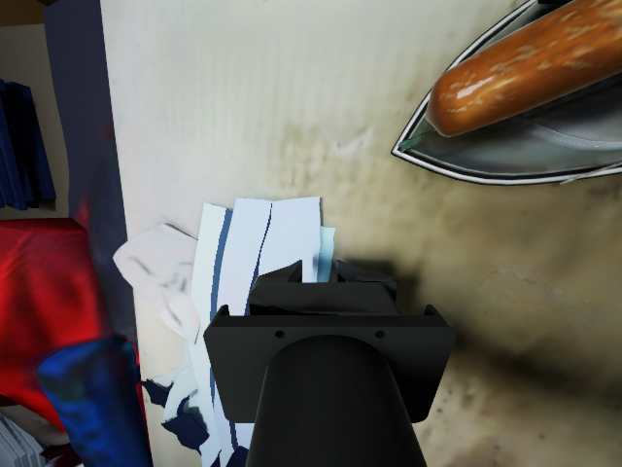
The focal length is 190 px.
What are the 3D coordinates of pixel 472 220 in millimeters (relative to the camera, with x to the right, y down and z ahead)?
(141, -11, 166)

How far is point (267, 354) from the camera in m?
0.08

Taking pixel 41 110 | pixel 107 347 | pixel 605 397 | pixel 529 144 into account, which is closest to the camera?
pixel 529 144

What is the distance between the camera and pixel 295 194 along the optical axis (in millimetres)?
216

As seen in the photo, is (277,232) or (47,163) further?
(47,163)

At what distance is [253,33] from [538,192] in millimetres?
298

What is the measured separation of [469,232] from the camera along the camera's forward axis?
0.553 ft

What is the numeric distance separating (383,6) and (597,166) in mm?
199

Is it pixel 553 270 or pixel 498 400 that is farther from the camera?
pixel 498 400

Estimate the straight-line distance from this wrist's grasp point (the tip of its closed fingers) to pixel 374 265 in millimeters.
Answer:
64

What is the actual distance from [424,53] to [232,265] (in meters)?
0.29

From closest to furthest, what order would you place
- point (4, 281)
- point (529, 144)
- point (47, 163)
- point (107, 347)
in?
point (529, 144)
point (4, 281)
point (107, 347)
point (47, 163)

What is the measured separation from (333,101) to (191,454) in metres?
0.72

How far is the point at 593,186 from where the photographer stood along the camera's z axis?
0.14 meters

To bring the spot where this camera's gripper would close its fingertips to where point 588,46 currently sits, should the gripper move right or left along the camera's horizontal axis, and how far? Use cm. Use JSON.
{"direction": "right", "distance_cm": 9.2}

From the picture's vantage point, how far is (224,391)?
8.9 centimetres

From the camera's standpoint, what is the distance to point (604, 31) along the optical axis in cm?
6.6

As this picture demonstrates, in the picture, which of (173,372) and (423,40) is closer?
(423,40)

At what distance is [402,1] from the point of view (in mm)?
152

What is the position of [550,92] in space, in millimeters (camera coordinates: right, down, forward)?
(100, -59, 79)

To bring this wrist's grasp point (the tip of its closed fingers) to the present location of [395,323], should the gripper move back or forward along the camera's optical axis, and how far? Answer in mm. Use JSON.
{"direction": "back", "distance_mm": 105}

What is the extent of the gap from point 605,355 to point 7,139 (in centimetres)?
99.6

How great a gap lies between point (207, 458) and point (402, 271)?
55.3 cm

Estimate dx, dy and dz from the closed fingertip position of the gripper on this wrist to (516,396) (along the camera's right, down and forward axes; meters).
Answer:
(0.190, 0.125, 0.001)

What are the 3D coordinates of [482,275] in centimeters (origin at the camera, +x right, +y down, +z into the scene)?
(15.5, 3.8, 17.2)

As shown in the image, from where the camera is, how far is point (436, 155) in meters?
0.15

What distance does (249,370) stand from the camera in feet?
0.27
